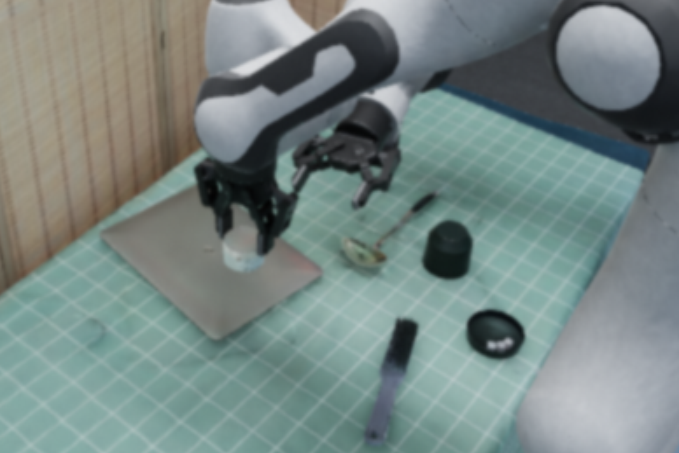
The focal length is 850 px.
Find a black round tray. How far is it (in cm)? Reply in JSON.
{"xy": [490, 319], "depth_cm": 125.7}
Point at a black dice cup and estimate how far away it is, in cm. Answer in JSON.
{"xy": [454, 254], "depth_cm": 129.9}
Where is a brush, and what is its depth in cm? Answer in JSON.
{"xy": [394, 362], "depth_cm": 115.5}
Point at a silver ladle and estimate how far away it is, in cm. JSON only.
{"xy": [361, 254], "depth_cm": 129.0}
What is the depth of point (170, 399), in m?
1.11
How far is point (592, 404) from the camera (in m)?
0.64
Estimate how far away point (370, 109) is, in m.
1.24
